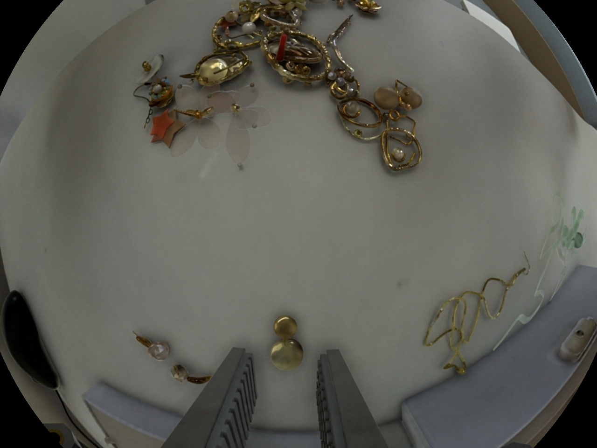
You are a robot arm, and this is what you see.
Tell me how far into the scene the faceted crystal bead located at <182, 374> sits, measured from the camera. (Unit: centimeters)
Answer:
Roughly 8.2 centimeters.
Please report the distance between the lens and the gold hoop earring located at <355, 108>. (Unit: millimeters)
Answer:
80 millimeters from the camera.
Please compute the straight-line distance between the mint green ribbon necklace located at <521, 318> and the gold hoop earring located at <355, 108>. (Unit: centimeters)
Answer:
Around 16.5 centimeters, point to point.
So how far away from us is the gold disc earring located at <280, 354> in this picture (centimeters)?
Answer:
Somewhere near 8.3 centimeters.
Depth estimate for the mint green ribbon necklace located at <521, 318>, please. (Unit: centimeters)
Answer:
Roughly 8.5 centimeters from the viewpoint.
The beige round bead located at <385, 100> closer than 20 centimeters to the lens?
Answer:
yes
